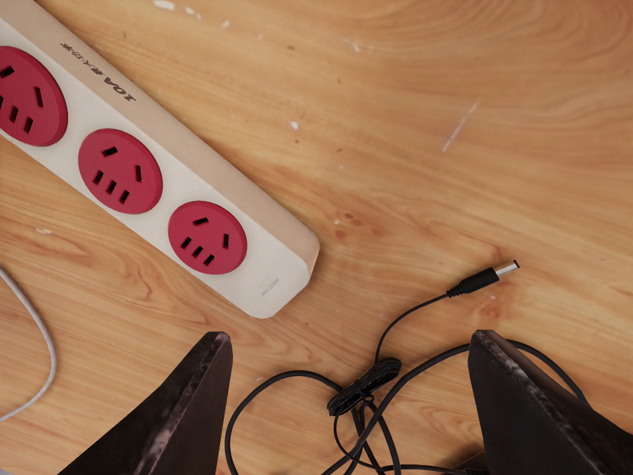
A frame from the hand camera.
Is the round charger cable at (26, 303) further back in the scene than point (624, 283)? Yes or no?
yes
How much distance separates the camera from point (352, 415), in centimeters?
22.8 cm
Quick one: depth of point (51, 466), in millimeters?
346 mm
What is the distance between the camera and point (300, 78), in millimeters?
142 mm
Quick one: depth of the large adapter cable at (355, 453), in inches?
8.8 in
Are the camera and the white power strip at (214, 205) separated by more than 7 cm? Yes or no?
yes
